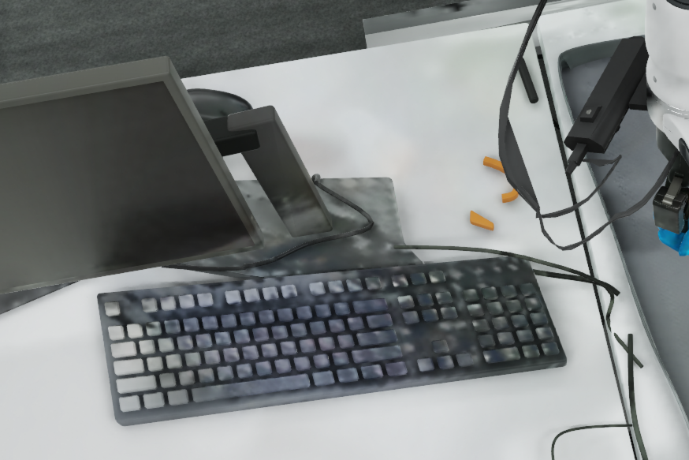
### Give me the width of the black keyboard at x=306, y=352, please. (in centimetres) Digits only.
14.3

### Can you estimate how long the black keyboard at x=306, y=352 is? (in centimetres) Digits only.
49.3

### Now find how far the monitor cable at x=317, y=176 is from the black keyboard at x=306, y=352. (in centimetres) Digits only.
20.0

